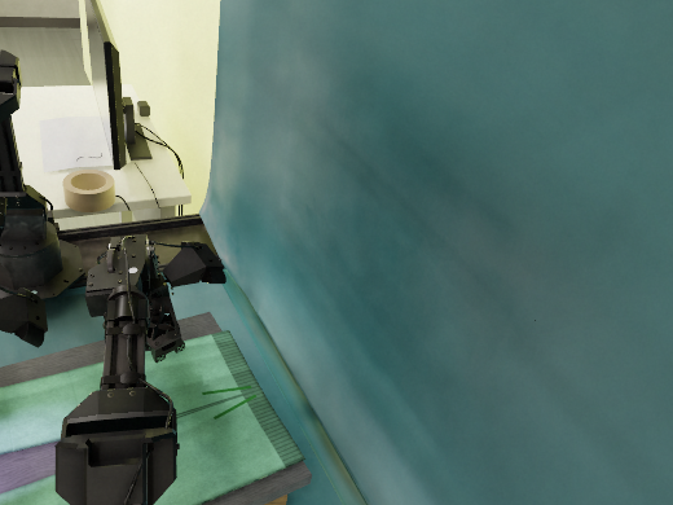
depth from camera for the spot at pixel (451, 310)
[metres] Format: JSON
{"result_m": 0.709}
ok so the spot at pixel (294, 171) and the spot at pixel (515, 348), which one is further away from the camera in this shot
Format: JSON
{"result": "spot at pixel (294, 171)"}
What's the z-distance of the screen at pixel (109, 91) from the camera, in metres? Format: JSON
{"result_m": 1.360}
